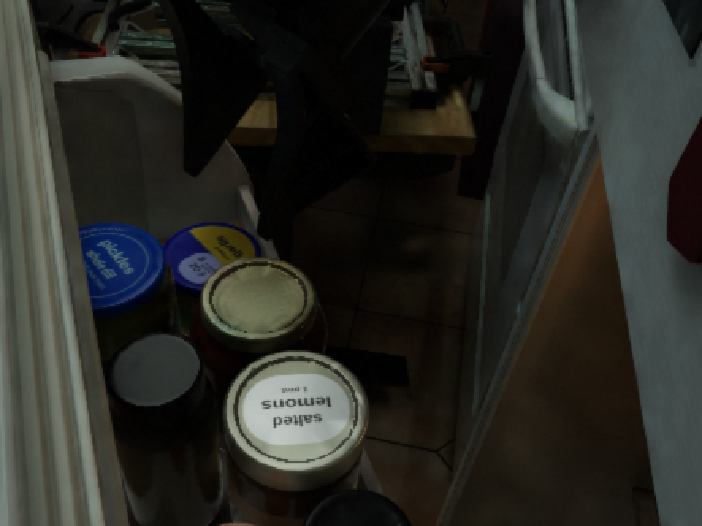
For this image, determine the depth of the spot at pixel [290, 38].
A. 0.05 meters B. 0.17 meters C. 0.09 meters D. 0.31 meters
D.
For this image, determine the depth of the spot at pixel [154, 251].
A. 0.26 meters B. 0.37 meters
B.
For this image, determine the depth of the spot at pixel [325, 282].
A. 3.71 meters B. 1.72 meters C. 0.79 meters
B.
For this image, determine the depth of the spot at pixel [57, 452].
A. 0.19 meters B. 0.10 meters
A.
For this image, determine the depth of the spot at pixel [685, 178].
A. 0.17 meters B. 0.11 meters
A.
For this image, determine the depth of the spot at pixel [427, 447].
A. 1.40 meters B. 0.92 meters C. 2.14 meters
A.
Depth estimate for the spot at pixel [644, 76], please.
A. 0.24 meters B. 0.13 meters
A.
